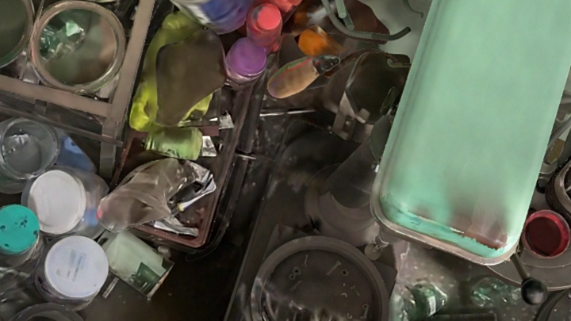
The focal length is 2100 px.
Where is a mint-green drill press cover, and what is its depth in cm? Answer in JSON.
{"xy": [445, 150], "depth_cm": 234.3}
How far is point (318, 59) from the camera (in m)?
2.903
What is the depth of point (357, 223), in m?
3.186
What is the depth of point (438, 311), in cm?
328.8
